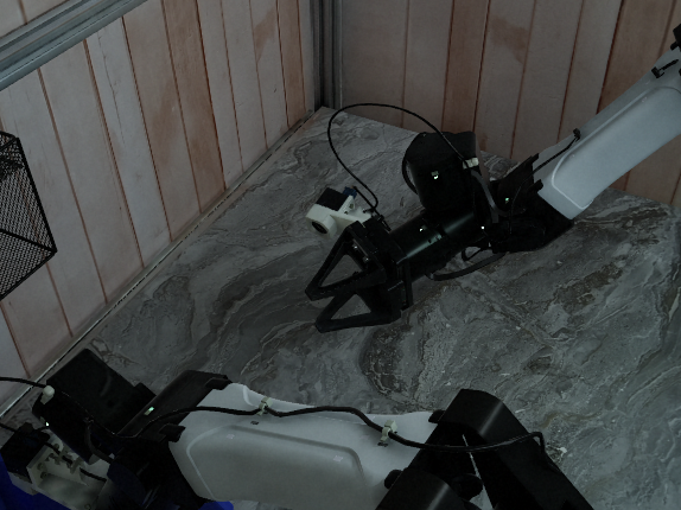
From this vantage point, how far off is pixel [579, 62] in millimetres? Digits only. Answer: 1297
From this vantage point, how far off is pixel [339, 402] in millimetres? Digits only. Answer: 1008
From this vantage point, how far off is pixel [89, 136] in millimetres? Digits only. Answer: 1051
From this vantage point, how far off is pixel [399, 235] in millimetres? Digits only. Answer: 915
